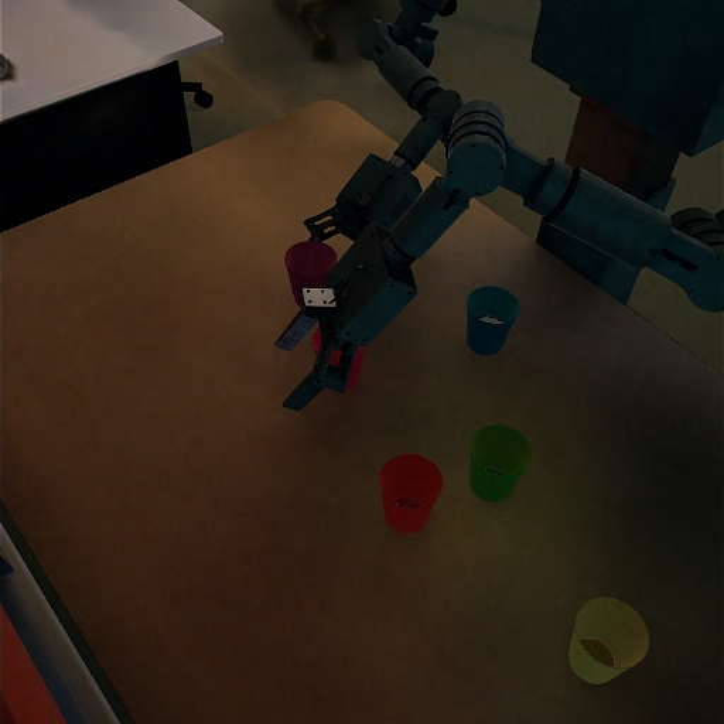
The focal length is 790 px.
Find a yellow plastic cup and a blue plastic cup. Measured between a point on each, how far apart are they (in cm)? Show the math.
Yellow plastic cup: at (618, 637), depth ≈ 88.2 cm
Blue plastic cup: at (497, 320), depth ≈ 119.4 cm
Offset in the image plane ≈ 38.1 cm
Depth offset = 119.4 - 88.2 = 31.2 cm
Straight-line distance = √(offset in the image plane² + depth offset²) = √(38.1² + 31.2²) = 49.2 cm
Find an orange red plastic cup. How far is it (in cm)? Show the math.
Pixel: (406, 488)
Edge pixels: (410, 454), (410, 533)
Apparent size = 533 - 454 = 79 px
Real size ≈ 9.9 cm
Depth = focal length × real size / apparent size = 790 × 9.9 / 79 = 99.0 cm
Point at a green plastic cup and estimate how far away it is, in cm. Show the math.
Pixel: (502, 473)
Edge pixels: (500, 424), (500, 500)
Apparent size = 500 - 424 = 76 px
Real size ≈ 9.8 cm
Depth = focal length × real size / apparent size = 790 × 9.8 / 76 = 101.9 cm
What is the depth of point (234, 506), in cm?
100.7
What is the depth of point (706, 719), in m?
0.857
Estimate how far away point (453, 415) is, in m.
1.113
